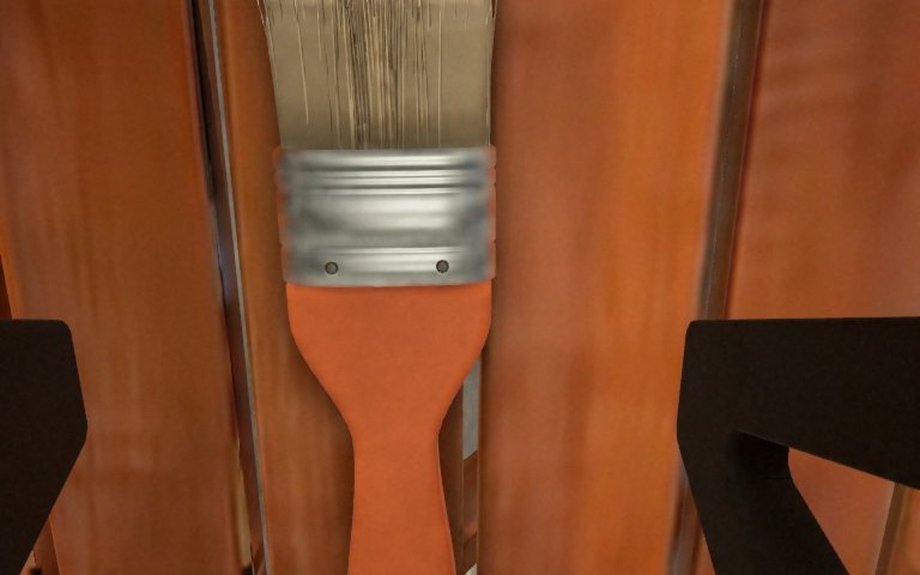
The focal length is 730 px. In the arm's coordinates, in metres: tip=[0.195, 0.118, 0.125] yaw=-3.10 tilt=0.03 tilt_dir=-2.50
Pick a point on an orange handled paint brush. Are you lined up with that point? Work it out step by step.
Orange handled paint brush: pixel (374, 96)
Going straight down, the gripper lands at: (400, 275)
Gap right in the image: about -0.003 m
Gap up in the image: about 0.028 m
Image right, in the arm's axes = (cos(yaw), sin(yaw)) = (cos(-3.10), sin(-3.10)) = (-0.999, -0.042)
Image up, in the arm's axes = (-sin(yaw), cos(yaw)) = (0.042, -0.999)
Move = gap right * image right + gap up * image up = -0.003 * (-0.999, -0.042) + 0.028 * (0.042, -0.999) = (0.004, -0.028) m
Goal = tip + move = (0.195, 0.118) + (0.004, -0.028) = (0.199, 0.090) m
Distance to move = sqrt(0.004^2 + (-0.028)^2) = 0.028 m
Lined up (within 0.02 m)? 0.028 >= 0.02, so no
